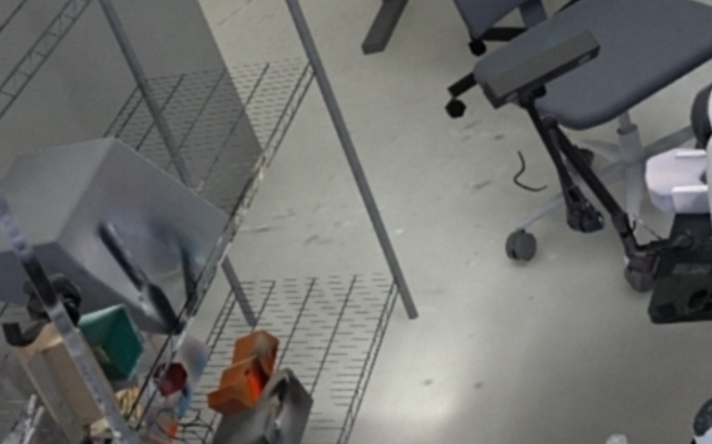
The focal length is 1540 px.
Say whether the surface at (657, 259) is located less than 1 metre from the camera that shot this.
No
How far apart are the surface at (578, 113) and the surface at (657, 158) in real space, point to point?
0.78 metres
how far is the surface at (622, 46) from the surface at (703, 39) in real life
0.18 metres
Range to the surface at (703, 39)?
3.35 metres
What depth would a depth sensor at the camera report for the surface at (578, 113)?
3.27 metres
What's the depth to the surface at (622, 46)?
3.43 metres
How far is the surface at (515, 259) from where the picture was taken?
3.72 metres
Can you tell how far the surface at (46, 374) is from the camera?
2.37 metres
